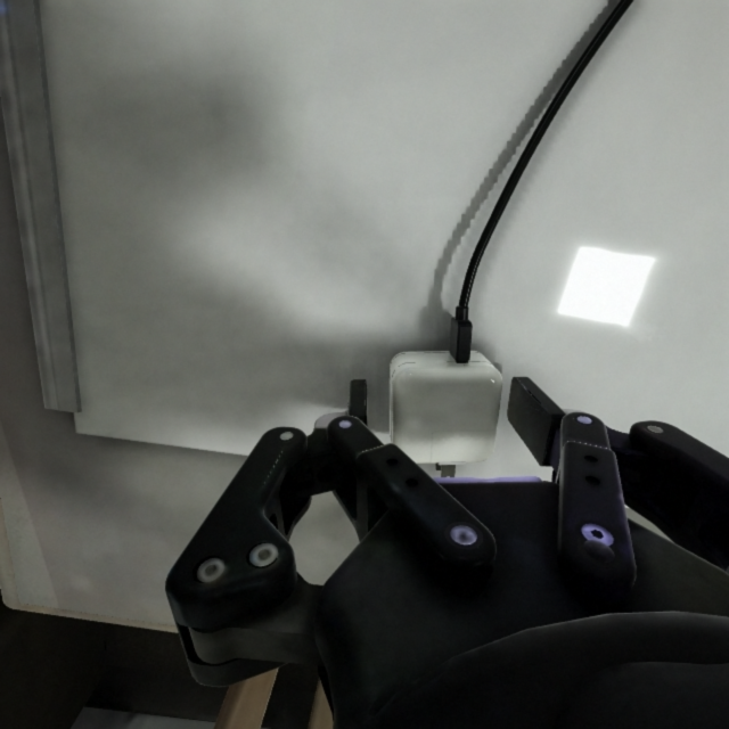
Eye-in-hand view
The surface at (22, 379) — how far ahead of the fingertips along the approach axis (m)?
about 0.015 m
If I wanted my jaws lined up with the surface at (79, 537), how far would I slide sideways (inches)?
left: 8.1 in
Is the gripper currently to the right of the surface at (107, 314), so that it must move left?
yes
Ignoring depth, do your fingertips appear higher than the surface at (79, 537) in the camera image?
yes
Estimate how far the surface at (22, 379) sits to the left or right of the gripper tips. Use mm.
left: 207 mm
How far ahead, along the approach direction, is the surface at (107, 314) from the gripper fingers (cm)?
about 0.5 cm
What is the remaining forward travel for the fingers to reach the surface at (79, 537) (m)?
about 0.012 m
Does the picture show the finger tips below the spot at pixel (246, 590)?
no
